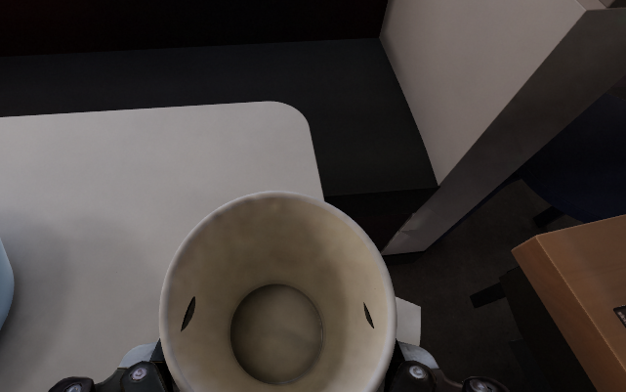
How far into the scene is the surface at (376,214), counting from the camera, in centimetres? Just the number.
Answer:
73.9
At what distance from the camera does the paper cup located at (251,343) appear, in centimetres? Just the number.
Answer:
20.7
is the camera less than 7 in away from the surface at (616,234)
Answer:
nope
